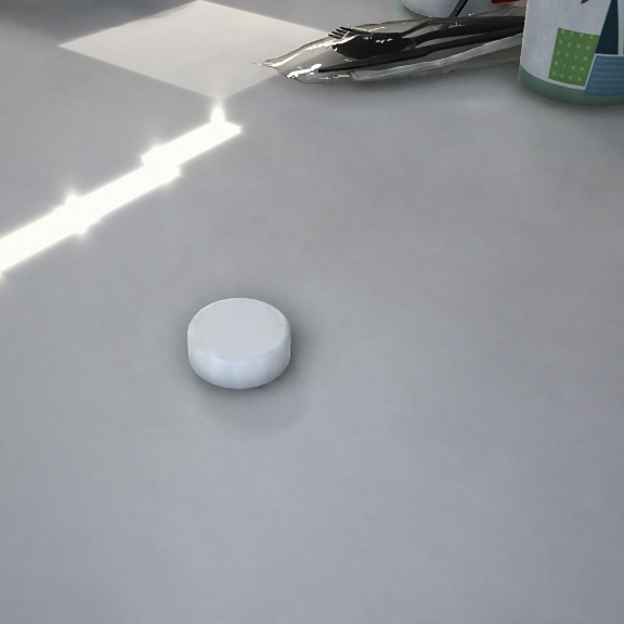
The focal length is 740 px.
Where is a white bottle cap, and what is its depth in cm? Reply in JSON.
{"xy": [259, 346], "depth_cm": 19.9}
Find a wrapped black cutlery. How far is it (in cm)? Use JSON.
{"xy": [395, 43], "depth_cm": 37.3}
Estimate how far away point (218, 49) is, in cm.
41.2
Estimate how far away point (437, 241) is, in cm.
26.2
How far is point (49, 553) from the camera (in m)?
0.160
